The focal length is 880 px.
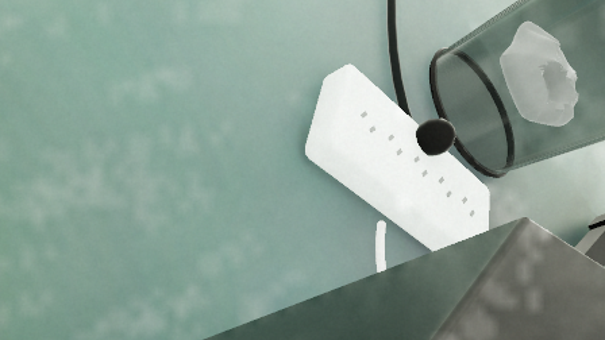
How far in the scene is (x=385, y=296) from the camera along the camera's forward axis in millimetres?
348

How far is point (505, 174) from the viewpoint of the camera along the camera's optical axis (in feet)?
3.086

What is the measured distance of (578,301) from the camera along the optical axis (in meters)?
0.355

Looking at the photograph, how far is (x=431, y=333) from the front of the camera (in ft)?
0.902

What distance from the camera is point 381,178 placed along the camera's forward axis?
707mm

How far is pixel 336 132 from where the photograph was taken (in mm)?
683

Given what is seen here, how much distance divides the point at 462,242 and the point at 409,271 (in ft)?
0.082

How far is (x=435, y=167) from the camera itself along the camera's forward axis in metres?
0.780

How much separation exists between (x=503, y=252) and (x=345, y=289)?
0.310ft

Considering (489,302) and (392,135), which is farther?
(392,135)

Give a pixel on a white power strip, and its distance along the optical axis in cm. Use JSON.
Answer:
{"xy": [405, 192], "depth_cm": 72.6}

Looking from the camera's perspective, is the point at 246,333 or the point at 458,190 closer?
the point at 246,333

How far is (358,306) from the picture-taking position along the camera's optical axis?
0.354 meters

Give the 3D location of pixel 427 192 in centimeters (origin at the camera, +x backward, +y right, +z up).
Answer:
(-75.3, 10.7, -1.9)

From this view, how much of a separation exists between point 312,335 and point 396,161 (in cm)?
39.7

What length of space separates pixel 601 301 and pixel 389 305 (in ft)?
0.334

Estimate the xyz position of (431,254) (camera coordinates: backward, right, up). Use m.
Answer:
(-0.373, 0.055, -0.036)

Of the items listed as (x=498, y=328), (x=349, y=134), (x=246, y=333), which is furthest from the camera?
(x=349, y=134)
